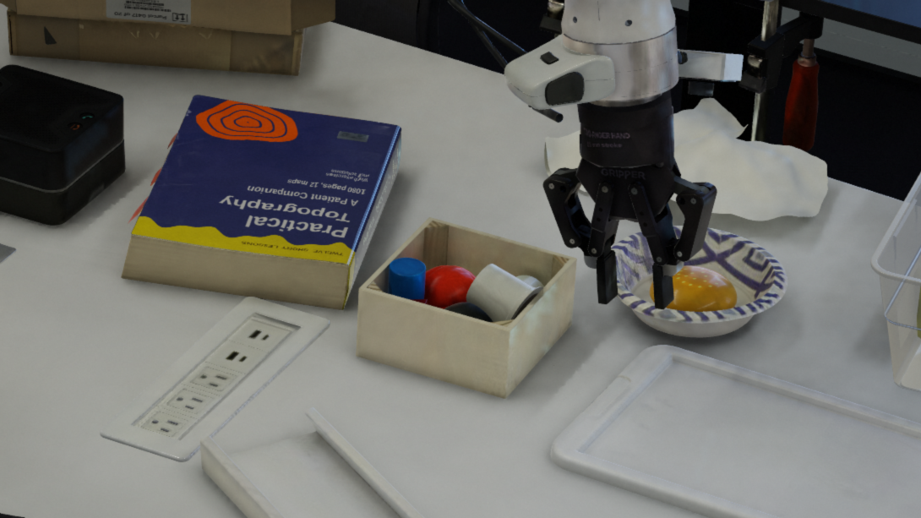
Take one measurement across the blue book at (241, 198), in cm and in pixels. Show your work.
Actual size: about 19.1 cm
Opposite edges: (150, 185), (378, 219)
Apparent size = sqrt((378 - 150)^2 + (219 - 185)^2) = 231 px
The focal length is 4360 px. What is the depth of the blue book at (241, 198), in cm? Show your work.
Depth = focal length * actual size / apparent size = 4360 * 19.1 / 231 = 360.5 cm
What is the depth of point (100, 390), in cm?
341.7
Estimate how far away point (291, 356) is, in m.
3.472
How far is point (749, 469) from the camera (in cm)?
336.8
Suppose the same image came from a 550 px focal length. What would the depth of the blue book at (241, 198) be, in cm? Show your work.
Depth = focal length * actual size / apparent size = 550 * 19.1 / 231 = 45.5 cm
